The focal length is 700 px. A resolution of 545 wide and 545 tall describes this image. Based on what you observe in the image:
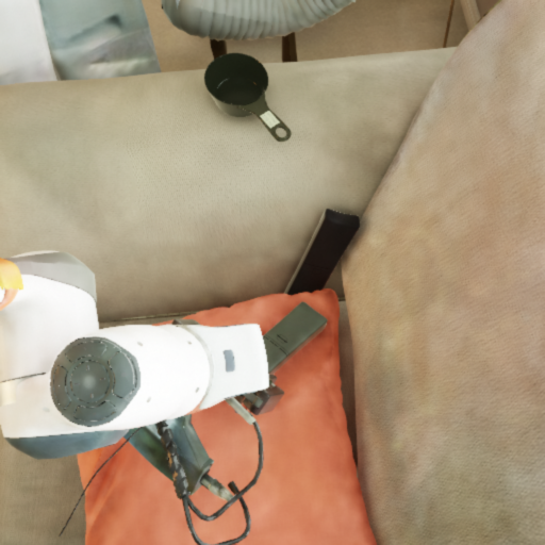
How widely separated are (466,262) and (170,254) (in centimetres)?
43.8

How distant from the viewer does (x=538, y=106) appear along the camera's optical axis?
72.2cm

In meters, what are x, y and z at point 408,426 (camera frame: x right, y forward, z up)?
(0.149, 0.772, -0.169)

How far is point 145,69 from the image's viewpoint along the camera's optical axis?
50.74 inches

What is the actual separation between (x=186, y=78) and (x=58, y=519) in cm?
64.1

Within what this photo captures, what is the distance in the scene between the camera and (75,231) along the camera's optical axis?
3.207 feet

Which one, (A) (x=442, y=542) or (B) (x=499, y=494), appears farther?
(A) (x=442, y=542)

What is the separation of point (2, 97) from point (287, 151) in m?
0.431

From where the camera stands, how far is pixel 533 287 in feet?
2.192

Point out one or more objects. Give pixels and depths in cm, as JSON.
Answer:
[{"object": "black measuring cup", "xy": [242, 96], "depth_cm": 96.6}, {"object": "black remote", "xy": [339, 237], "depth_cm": 94.6}, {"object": "remote control", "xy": [306, 327], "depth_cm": 93.7}]

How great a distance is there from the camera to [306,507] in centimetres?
79.3

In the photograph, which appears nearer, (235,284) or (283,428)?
(283,428)

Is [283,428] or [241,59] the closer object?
[283,428]

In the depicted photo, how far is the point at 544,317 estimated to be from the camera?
25.68 inches

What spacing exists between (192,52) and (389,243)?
1.316 metres

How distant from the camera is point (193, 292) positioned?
1077 mm

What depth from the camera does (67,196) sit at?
958 mm

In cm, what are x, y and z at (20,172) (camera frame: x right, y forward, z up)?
(-34.4, 95.9, 13.6)
